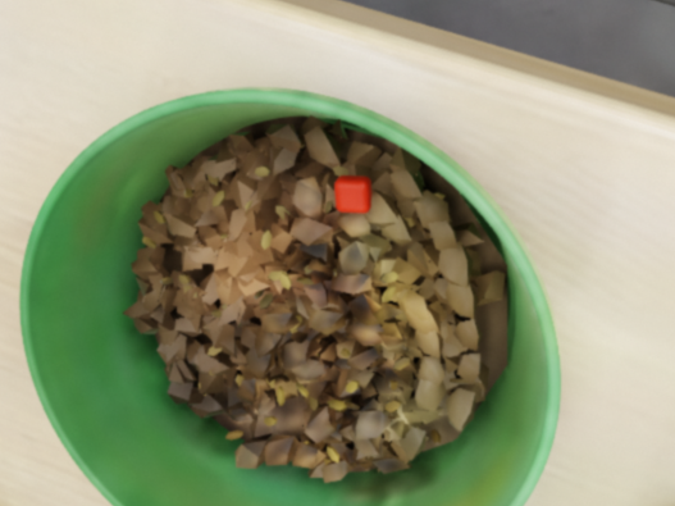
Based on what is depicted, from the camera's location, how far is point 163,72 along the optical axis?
0.229 metres

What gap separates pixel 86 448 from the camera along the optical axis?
216mm

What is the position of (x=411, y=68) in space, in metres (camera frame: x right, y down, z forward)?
(0.018, -0.044, 0.210)

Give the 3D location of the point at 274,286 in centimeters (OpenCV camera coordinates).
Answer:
(-1.5, 0.8, 21.7)

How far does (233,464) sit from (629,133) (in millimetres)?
130

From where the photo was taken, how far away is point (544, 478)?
0.779ft

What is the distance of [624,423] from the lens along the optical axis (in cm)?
22.6

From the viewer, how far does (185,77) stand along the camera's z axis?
227 millimetres

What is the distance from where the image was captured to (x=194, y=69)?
0.226 metres

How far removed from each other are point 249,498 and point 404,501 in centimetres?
4.0

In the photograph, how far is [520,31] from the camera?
1136 millimetres

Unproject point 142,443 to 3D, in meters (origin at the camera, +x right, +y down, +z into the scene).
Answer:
(-0.049, 0.048, 0.226)

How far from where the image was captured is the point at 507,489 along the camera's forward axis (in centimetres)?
18.8

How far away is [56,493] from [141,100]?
13.6cm

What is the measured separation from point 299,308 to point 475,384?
0.046m

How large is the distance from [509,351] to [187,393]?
8.4cm

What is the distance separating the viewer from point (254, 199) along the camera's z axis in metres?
0.206
